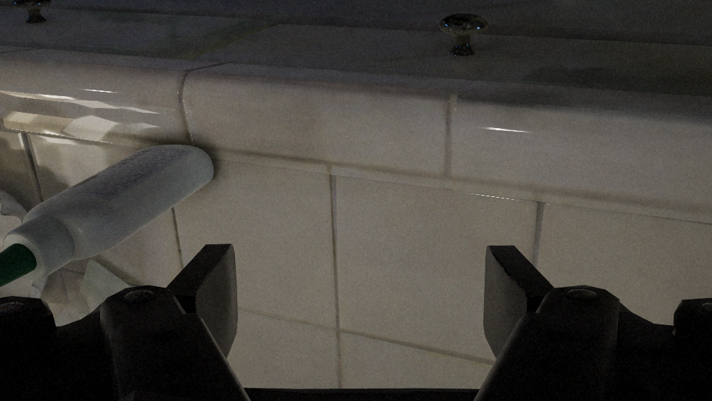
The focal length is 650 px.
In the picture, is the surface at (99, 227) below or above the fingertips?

Above.

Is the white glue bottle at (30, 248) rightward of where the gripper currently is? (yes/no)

No.

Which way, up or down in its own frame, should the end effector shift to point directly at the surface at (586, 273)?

Down.

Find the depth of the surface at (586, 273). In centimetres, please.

32.6cm.

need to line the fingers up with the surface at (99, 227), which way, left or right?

Left.

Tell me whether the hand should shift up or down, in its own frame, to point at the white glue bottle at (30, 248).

Down.

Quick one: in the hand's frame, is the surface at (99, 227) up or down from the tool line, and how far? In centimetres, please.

2.3cm down.

